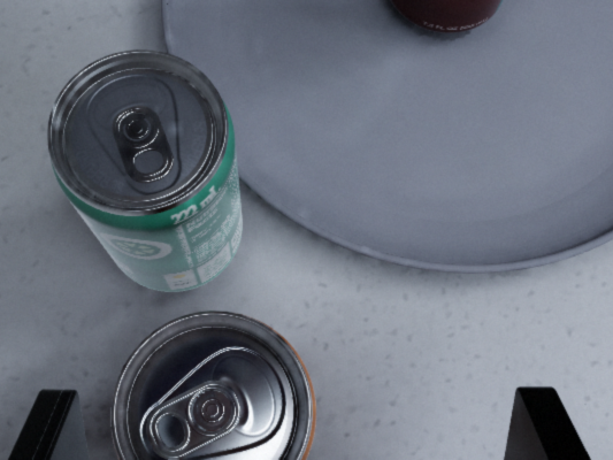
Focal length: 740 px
| camera range gap pixel (321,304) over the green soda can at (178,171) | 9.4 centimetres |
| estimated 3D distance, pixel (393,389) to pixel (504,291) | 6.4 centimetres |
| additional distance pixel (289,43) beyond pixel (557,423) | 21.4 centimetres |
| sensor-to-pixel (608,28) distance | 36.0 centimetres |
| range to pixel (515,135) | 34.0 centimetres |
| viewer distance to pixel (393,389) | 30.5 centimetres |
| pixel (504,291) distance from viewpoint | 32.0 centimetres |
